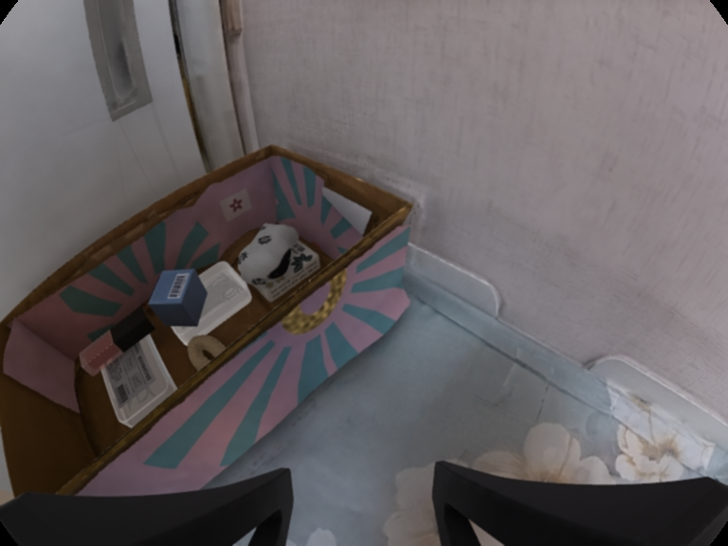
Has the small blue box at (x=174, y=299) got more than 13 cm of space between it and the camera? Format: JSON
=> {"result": true}
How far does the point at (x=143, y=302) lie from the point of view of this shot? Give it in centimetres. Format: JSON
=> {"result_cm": 24.1}
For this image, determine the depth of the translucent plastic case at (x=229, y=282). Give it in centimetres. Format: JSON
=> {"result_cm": 25.9}
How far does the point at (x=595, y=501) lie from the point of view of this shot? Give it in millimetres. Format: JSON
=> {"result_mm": 23}
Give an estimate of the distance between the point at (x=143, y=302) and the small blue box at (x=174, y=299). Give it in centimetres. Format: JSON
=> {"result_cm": 7.8}
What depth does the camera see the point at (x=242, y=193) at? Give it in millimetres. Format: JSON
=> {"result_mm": 275}
